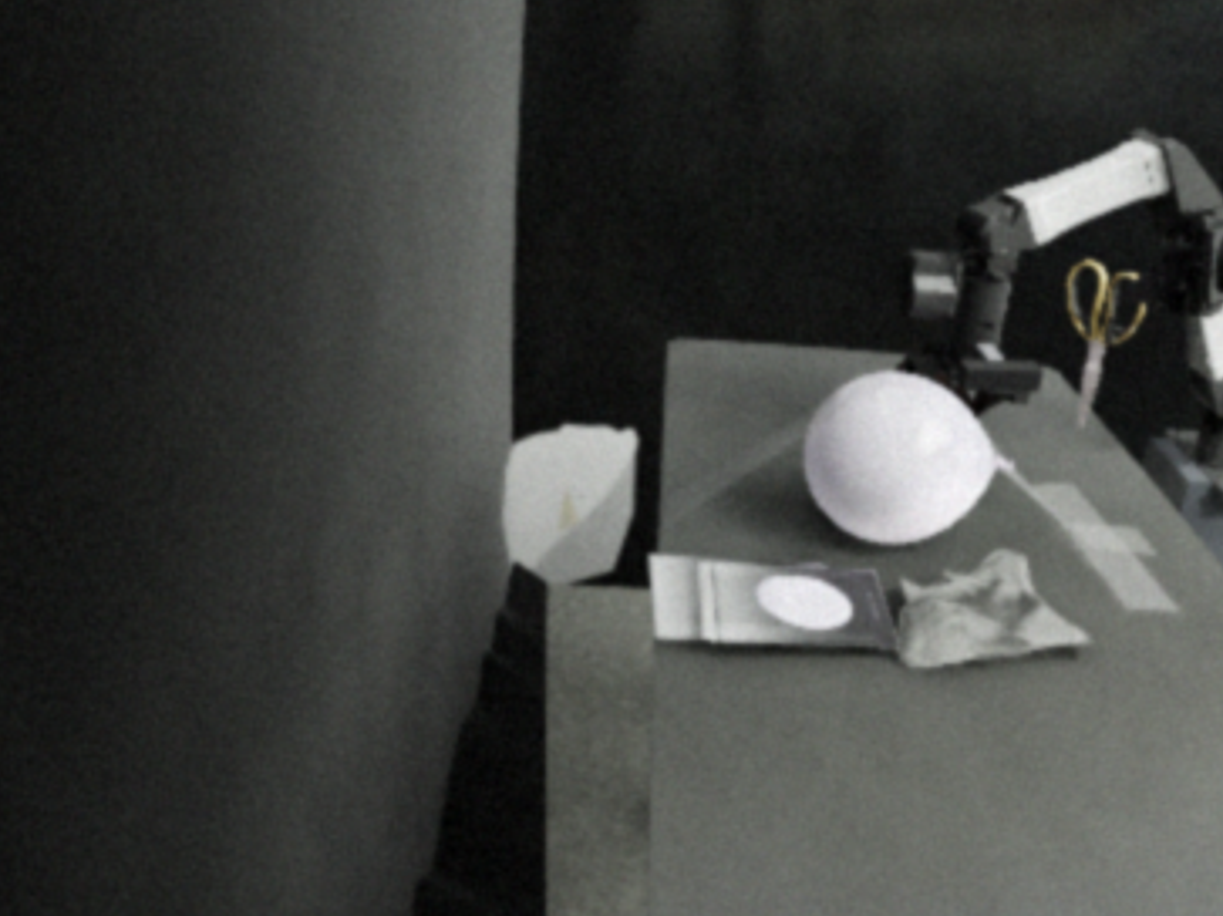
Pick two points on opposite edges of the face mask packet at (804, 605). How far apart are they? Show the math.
Physical size: about 15.0 cm
Endpoints: (714, 601), (885, 609)
Size in pixels = sqrt((885 - 714)^2 + (609 - 601)^2) = 171 px
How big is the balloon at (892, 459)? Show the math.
Physical size: about 16.7 cm
Endpoints: (832, 520), (955, 397)
Size in pixels = sqrt((955 - 832)^2 + (520 - 397)^2) = 174 px
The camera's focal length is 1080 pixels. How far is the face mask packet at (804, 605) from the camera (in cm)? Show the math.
Depth = focal length * physical size / size in pixels = 1080 * 15.0 / 171 = 94.7 cm
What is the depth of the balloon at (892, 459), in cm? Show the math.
Depth = focal length * physical size / size in pixels = 1080 * 16.7 / 174 = 103.7 cm
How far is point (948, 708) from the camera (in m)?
0.839
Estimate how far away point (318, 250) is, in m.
0.910
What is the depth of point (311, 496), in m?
0.951
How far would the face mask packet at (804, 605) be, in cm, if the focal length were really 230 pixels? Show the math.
Depth = focal length * physical size / size in pixels = 230 * 15.0 / 171 = 20.2 cm
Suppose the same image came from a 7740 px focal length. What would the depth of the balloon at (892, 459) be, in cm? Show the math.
Depth = focal length * physical size / size in pixels = 7740 * 16.7 / 174 = 742.9 cm
